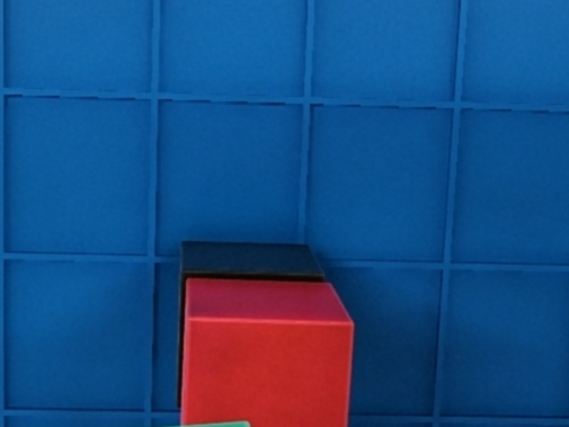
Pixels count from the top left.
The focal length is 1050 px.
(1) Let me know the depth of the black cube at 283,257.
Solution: Estimated at 27.1 centimeters.
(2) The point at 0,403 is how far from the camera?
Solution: Roughly 28.9 centimeters.
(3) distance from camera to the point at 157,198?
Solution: 28.5 centimeters or so.
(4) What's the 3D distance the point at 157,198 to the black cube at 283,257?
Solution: Around 4.0 centimeters.
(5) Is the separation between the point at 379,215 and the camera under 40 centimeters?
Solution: Yep.
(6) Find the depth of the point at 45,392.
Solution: Estimated at 29.1 centimeters.
